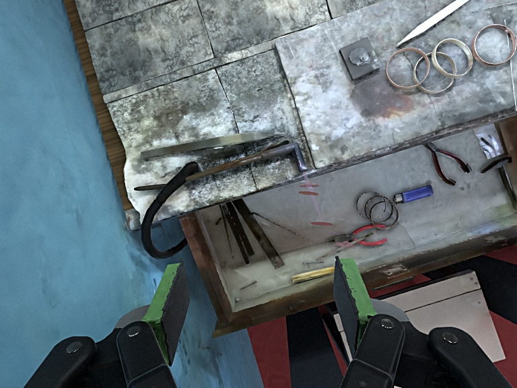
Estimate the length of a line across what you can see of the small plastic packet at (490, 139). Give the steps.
Real size ≈ 4.4 cm
Edges: (480, 144), (499, 136)
Apparent size = √((499 − 480)² + (144 − 136)²) = 21 px
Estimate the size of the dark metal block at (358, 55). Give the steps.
Real size ≈ 5.3 cm
Edges: (353, 43), (366, 74)
Apparent size = √((366 − 353)² + (74 − 43)²) = 34 px
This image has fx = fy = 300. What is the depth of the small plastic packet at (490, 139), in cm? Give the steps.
Depth = focal length × real size ÷ apparent size = 300 × 4.4 ÷ 21 = 62.9 cm
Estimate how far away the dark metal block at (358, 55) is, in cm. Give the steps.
Depth = focal length × real size ÷ apparent size = 300 × 5.3 ÷ 34 = 46.8 cm
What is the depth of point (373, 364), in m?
0.090
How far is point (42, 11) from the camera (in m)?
0.479
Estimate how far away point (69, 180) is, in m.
0.419
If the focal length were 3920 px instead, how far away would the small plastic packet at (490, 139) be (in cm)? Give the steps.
Depth = focal length × real size ÷ apparent size = 3920 × 4.4 ÷ 21 = 821.3 cm
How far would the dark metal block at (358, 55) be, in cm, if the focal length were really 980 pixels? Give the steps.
Depth = focal length × real size ÷ apparent size = 980 × 5.3 ÷ 34 = 152.8 cm
